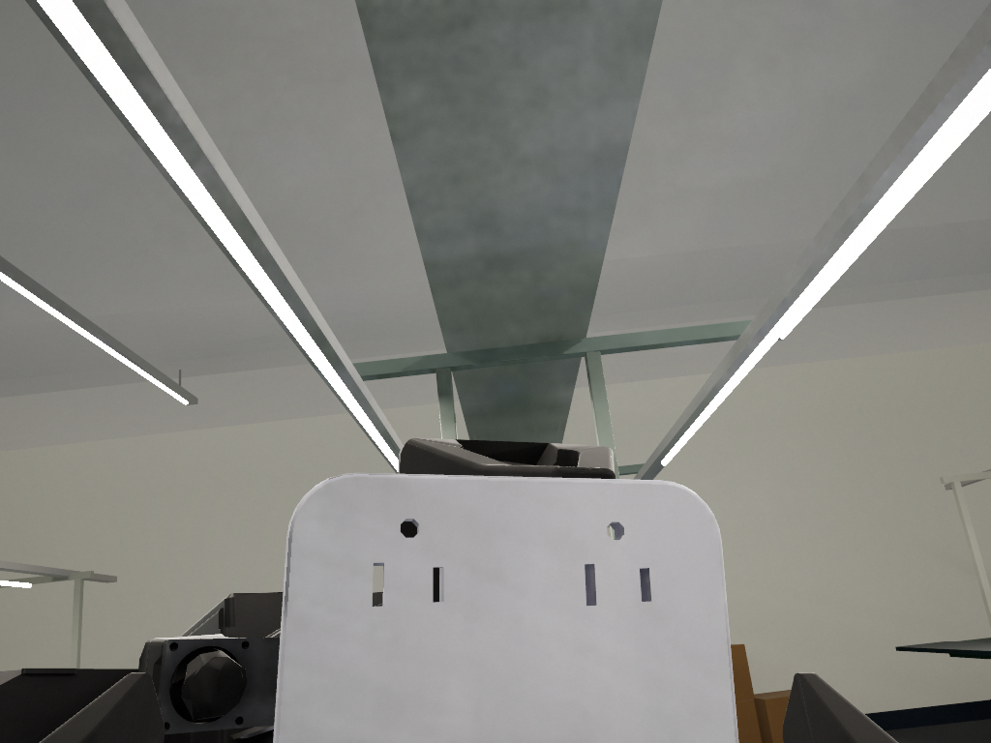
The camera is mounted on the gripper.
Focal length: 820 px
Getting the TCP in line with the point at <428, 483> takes 1.1 centimeters to the left and 0.5 centimeters up.
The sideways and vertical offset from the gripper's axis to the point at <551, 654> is 1.5 centimeters to the right and 2.3 centimeters down.
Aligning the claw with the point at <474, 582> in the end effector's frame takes 0.1 centimeters to the left and 1.1 centimeters down.
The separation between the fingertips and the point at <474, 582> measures 4.1 centimeters.
